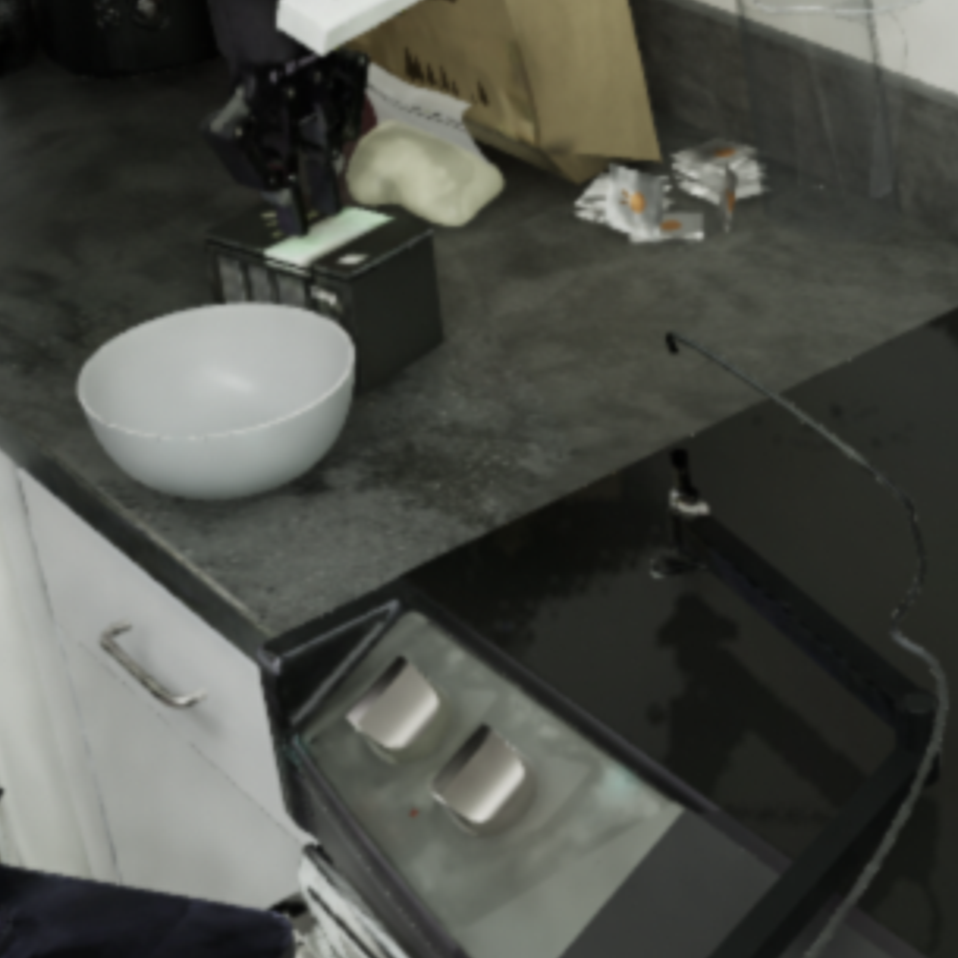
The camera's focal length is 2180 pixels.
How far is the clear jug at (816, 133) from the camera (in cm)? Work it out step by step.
Physical span ≈ 16.8 cm
Edge pixels: (813, 238), (821, 16)
Apparent span = √((821 - 813)² + (238 - 16)²) = 222 px
Depth = focal length · physical span / apparent span = 2180 · 16.8 / 222 = 165.0 cm
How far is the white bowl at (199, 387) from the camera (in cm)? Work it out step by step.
Physical span ≈ 16.9 cm
Edge pixels: (78, 402), (351, 402)
Apparent span = 351 - 78 = 273 px
Depth = focal length · physical span / apparent span = 2180 · 16.9 / 273 = 135.0 cm
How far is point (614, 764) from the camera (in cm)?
110.0
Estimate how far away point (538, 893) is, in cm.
107.5
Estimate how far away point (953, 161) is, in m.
1.581
